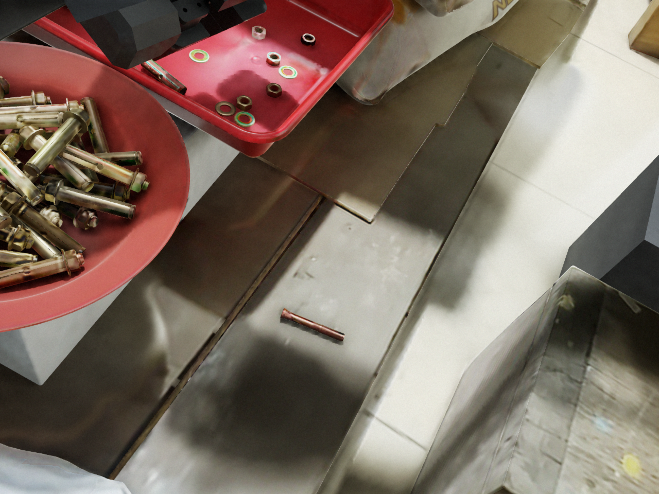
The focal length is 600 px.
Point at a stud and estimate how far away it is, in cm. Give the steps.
Position in the image: (287, 314)
Endpoints: (282, 312), (343, 339)
Apparent size = √((343 − 282)² + (339 − 312)²) = 67 px
Real size ≈ 5.5 cm
Distance = focal length × real size / apparent size = 600 × 5.5 / 67 = 49.3 cm
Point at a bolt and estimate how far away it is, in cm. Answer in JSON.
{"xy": [135, 185], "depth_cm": 37.8}
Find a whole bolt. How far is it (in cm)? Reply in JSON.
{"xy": [47, 153], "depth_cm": 35.0}
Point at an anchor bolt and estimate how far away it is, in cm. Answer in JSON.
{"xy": [61, 240], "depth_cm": 35.8}
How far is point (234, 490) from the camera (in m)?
0.415
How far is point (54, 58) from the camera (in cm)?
41.5
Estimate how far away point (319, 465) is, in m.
0.438
